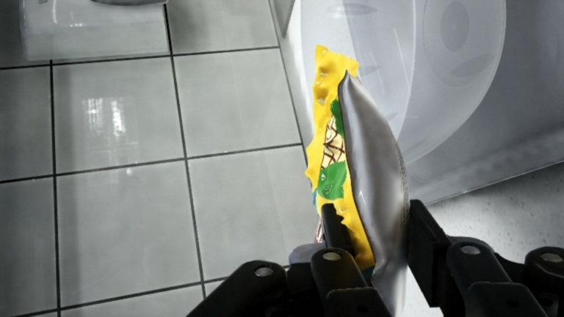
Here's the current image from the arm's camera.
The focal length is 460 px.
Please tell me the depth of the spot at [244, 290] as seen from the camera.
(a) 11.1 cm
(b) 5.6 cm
a
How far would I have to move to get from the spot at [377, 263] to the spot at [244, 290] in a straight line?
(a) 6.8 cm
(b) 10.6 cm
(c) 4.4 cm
c
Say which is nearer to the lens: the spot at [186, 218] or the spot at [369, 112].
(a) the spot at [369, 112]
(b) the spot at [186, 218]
a
